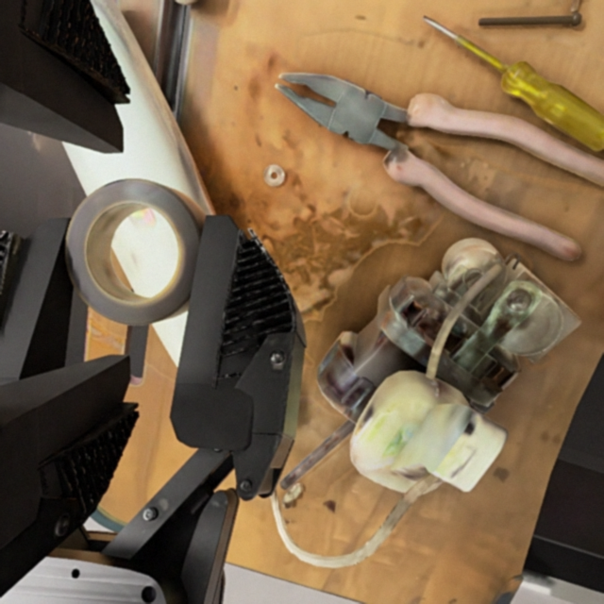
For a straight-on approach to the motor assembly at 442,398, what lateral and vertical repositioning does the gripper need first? right 12.7 cm and down 7.3 cm
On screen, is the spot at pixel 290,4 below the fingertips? no
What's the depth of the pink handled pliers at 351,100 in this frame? ~30.0 cm
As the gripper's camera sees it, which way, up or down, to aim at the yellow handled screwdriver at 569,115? up
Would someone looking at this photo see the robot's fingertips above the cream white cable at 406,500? yes
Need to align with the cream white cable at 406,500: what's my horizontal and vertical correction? right 10.7 cm and down 11.2 cm
